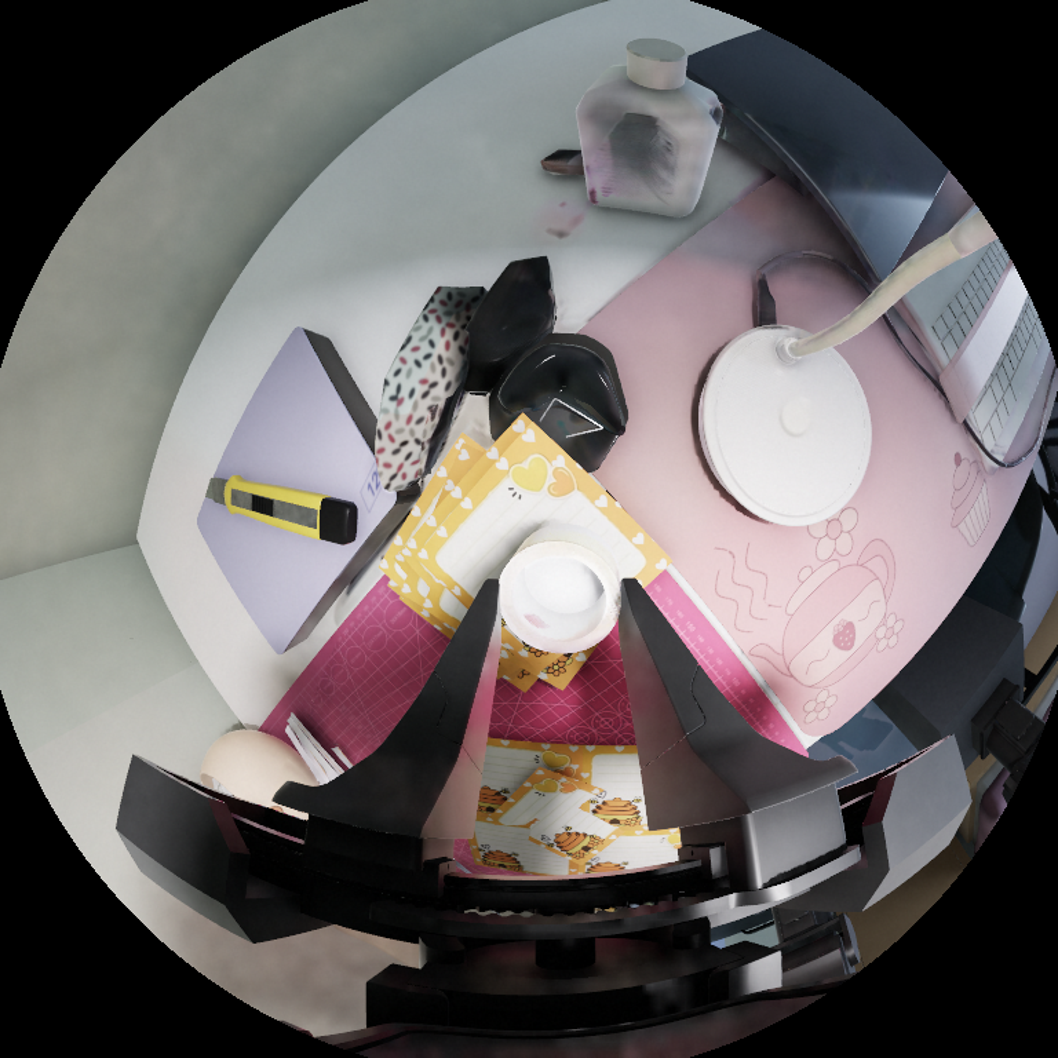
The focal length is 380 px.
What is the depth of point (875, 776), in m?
0.06
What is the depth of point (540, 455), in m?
0.17
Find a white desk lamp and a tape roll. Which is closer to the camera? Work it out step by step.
White desk lamp: pixel (772, 442), depth ≈ 14.6 cm
Tape roll: pixel (572, 571), depth ≈ 11.9 cm
Depths: 11.9 < 14.6
Closer: tape roll
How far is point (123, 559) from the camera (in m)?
0.30
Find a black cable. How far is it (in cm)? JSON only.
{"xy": [768, 303], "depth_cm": 14.1}
